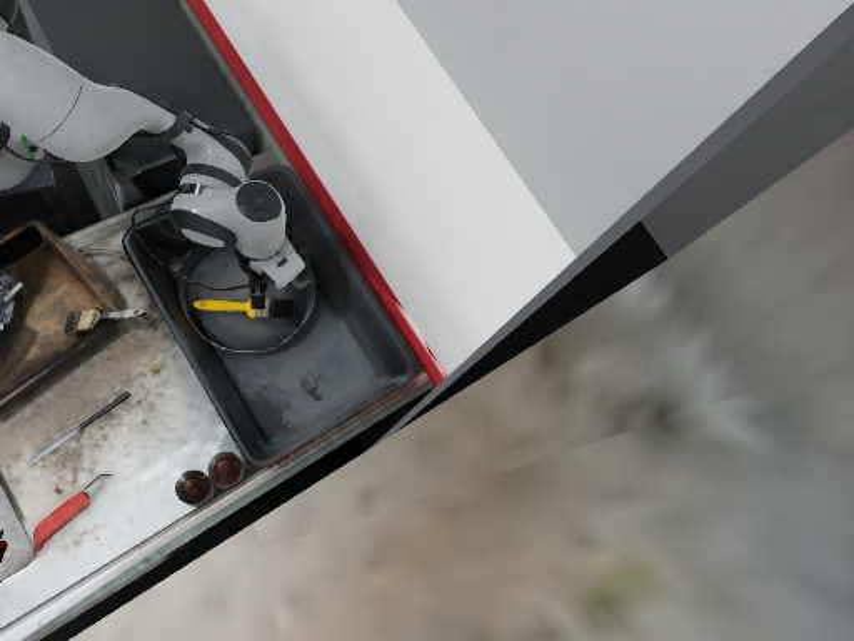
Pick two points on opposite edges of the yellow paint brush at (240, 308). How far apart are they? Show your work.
Physical size ≈ 20.6 cm
Edge pixels: (195, 308), (293, 308)
Size in the image = 293 - 195 = 98 px
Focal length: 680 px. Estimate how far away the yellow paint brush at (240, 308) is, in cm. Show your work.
Distance = focal length · physical size / size in the image = 680 · 20.6 / 98 = 142.9 cm
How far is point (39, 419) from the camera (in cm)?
133.4
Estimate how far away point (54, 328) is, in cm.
138.7
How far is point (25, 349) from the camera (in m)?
1.362
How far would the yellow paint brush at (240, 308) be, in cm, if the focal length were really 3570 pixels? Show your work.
Distance = focal length · physical size / size in the image = 3570 · 20.6 / 98 = 750.4 cm
